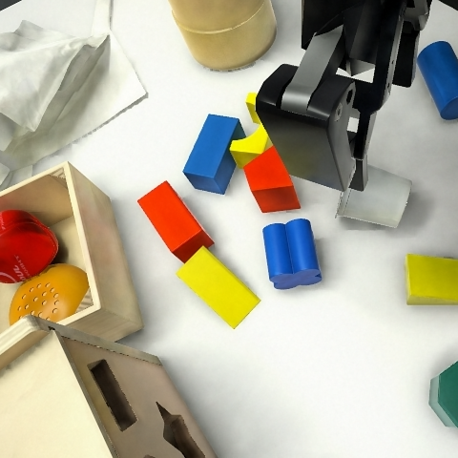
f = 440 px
Is the blue block located at (298, 239)'s width bigger than 50mm? Return JSON.
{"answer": false}

Measure the straight-line distance from the red block located at (281, 197) to the red juggling ball located at (31, 244). In millimeters, please. Return JSON.
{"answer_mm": 199}

